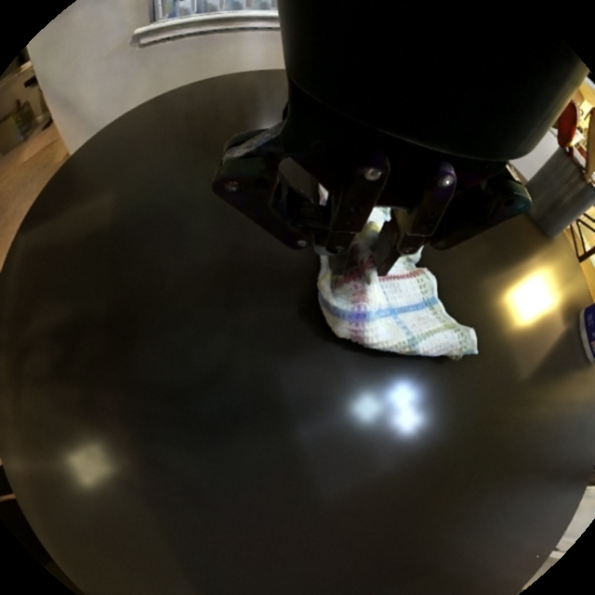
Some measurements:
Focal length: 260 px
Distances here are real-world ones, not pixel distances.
Q: Determine the distance from point column 344, row 188 to point column 369, row 528. A rough figure will do. Tell me briefly.
A: approx 22 cm
Q: What's the distance to point column 226, row 197 from the camera position? A rough figure will do. Answer in a sentence.
A: Its depth is about 9 cm.
Q: Where along the depth axis is point column 344, row 188, counting from the camera? A rough figure will do. Tell me briefly.
A: 8 cm, roughly.
Q: Point column 260, row 324 is how far from the camera? A rough figure will do. Tell me briefly.
A: Roughly 18 cm from the viewpoint.
Q: Can you tell how far point column 434, row 536 is from the camera? A rough figure will do. Tell me briefly.
A: Approximately 12 cm.
